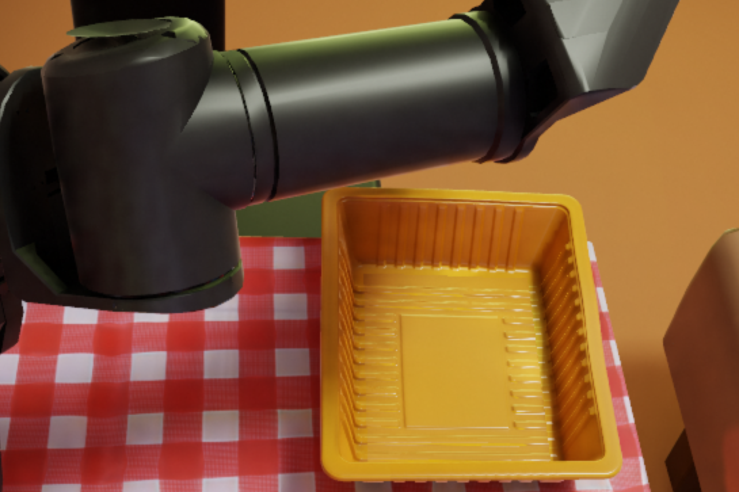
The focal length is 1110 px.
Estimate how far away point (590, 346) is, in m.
0.806
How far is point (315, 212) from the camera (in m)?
1.480
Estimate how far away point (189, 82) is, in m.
0.486
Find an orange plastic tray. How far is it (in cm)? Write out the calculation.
Location: (415, 346)
Edge pixels: (320, 334), (600, 334)
Size in pixels = 600 - 320 = 280 px
Real size ≈ 20.3 cm
Distance = focal length * real size / size in pixels = 1110 * 20.3 / 280 = 80.5 cm
